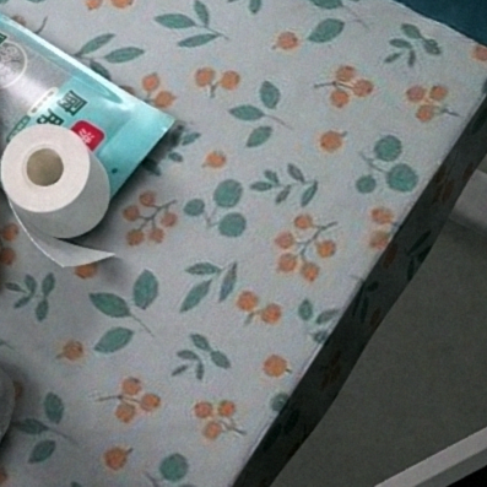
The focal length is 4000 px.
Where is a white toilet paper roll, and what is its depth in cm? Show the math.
Pixel: (57, 209)
Opposite edges: (36, 124), (83, 264)
Apparent size = sqrt((83 - 36)**2 + (264 - 124)**2) = 148 px
Real size ~ 15.6 cm
Depth = focal length * real size / apparent size = 4000 * 15.6 / 148 = 421.6 cm
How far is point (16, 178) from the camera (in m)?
4.202
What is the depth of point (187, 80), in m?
4.365
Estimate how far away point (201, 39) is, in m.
4.385
